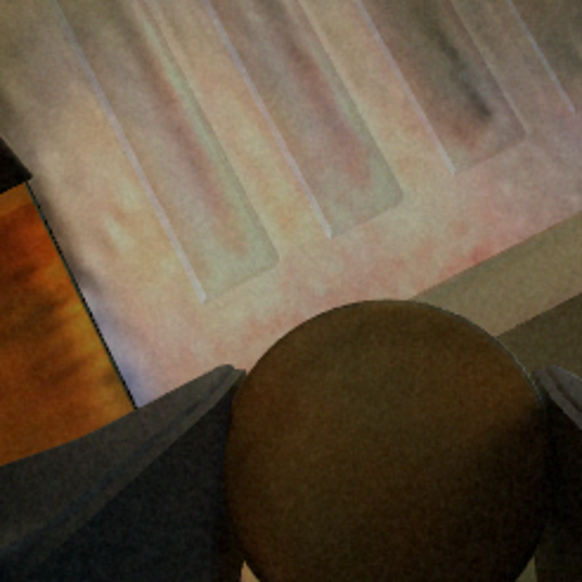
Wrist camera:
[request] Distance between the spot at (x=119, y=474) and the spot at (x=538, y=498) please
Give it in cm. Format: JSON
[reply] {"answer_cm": 4.2}
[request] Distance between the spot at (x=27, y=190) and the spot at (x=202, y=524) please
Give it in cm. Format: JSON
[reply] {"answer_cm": 8.2}
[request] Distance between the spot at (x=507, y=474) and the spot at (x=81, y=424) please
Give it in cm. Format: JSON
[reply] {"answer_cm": 7.3}
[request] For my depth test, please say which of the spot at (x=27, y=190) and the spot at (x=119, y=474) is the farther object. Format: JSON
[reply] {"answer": "spot at (x=27, y=190)"}
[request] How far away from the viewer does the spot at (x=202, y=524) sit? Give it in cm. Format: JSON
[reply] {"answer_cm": 10.6}
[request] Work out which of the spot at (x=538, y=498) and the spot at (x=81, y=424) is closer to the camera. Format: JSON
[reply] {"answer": "spot at (x=538, y=498)"}
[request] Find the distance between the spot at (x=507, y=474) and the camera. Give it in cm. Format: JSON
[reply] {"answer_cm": 11.2}
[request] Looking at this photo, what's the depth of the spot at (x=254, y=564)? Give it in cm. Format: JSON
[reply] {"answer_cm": 11.2}
